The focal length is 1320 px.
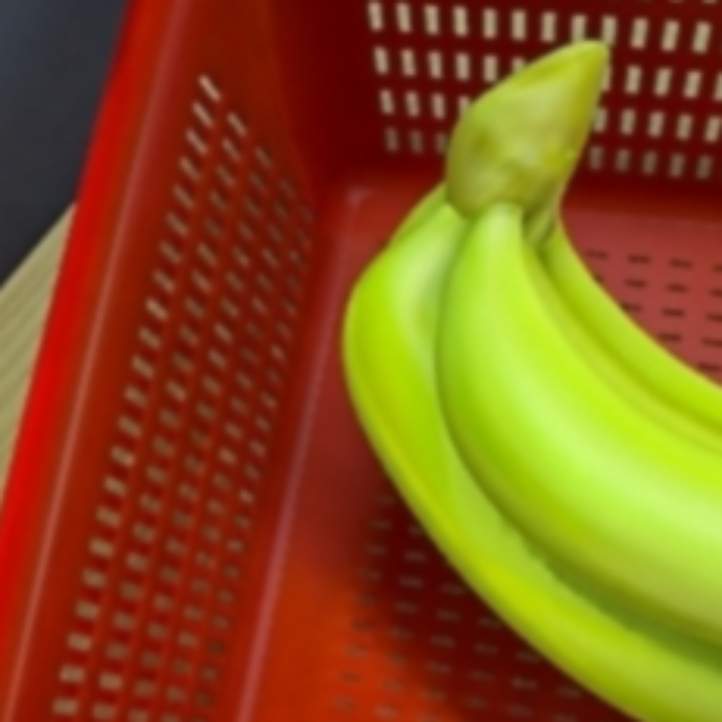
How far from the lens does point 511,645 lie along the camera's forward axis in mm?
361

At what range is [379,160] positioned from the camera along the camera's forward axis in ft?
1.326

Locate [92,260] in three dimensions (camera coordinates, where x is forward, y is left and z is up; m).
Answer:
(0.294, 0.060, 0.022)

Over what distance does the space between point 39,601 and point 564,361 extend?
0.391ft

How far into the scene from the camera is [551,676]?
35.7 cm

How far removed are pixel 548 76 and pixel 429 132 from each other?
115 millimetres

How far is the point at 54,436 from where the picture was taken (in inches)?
11.12

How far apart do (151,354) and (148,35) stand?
0.242ft

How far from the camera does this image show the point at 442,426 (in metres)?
0.277

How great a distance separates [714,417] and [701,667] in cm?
6.4

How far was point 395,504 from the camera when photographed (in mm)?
378

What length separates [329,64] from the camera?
366 millimetres

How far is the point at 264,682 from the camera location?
0.367 metres

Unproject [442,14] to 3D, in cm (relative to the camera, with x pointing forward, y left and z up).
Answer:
(34.0, -2.0, 8.6)

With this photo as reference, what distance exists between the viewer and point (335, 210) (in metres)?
0.405

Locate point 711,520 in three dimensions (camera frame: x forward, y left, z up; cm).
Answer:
(25.0, -6.5, -3.0)
